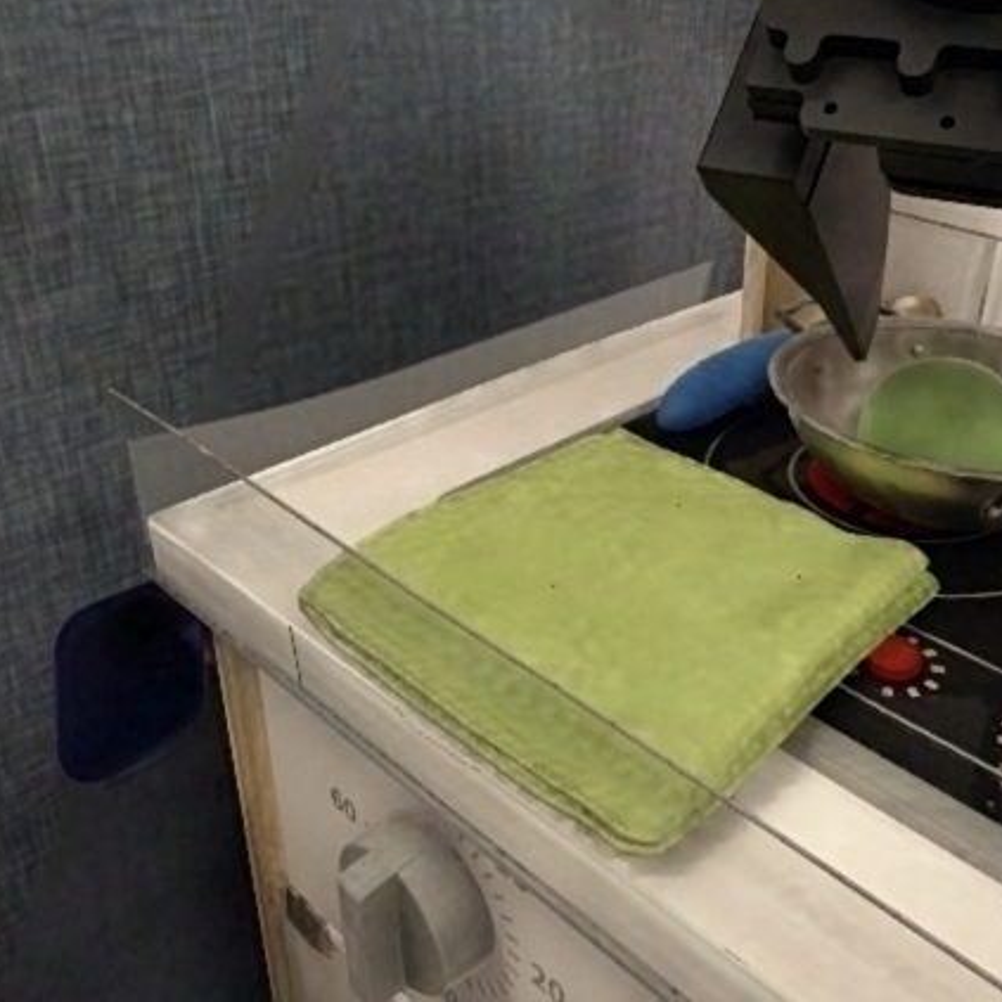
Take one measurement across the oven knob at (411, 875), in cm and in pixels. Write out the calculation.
True size ~ 4.1 cm
Endpoints: (403, 807), (426, 994)
Apparent size = sqrt((426 - 403)**2 + (994 - 807)**2) = 188 px
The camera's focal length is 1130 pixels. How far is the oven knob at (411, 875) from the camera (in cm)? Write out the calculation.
Depth = focal length * true size / apparent size = 1130 * 4.1 / 188 = 24.6 cm
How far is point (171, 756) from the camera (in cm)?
42.4
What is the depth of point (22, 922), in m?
0.400
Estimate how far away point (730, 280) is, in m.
0.594
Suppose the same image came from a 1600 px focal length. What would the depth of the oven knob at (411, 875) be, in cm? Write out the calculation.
Depth = focal length * true size / apparent size = 1600 * 4.1 / 188 = 34.9 cm
